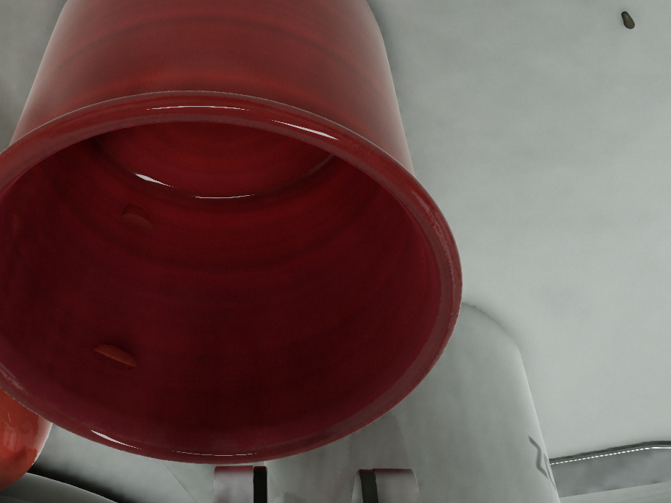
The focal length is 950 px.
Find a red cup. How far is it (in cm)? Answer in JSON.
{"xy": [180, 85], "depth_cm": 14.9}
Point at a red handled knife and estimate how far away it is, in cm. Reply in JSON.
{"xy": [618, 475], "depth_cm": 32.5}
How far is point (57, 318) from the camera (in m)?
0.20
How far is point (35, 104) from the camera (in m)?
0.17
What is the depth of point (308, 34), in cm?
17.1
